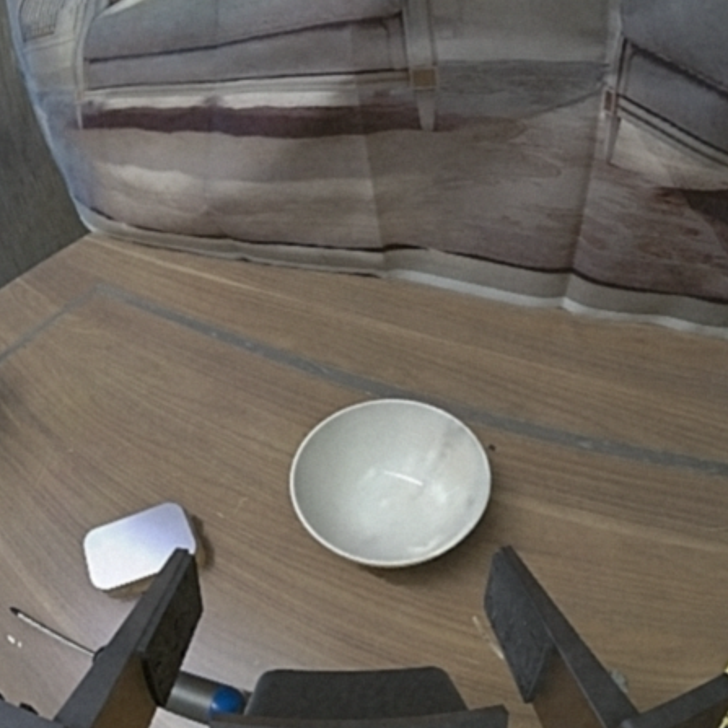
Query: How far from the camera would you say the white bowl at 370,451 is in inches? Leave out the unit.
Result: 15.1
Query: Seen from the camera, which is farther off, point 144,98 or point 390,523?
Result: point 144,98
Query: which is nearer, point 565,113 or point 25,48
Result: point 565,113
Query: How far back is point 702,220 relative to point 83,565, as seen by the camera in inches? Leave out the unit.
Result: 2.2
